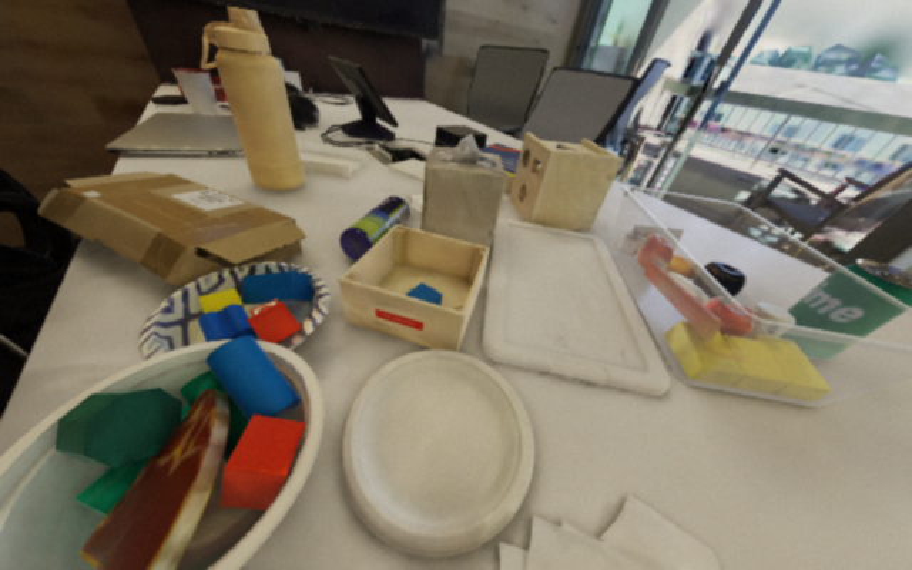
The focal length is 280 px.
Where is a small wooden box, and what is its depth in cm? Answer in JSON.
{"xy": [399, 270], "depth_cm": 40.0}
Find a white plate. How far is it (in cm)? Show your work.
Position in the image: (426, 459)
Edge pixels: (339, 453), (534, 453)
Size in the image = 534 - 339 = 195 px
True size ≈ 14.6 cm
Depth = focal length · true size / size in the image = 280 · 14.6 / 195 = 21.0 cm
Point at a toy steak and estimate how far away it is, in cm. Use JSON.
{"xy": [140, 523], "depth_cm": 14.0}
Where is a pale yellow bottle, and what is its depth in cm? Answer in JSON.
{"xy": [262, 147], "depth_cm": 49.7}
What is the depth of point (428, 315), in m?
0.277
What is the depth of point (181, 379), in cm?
20.6
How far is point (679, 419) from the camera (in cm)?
27.8
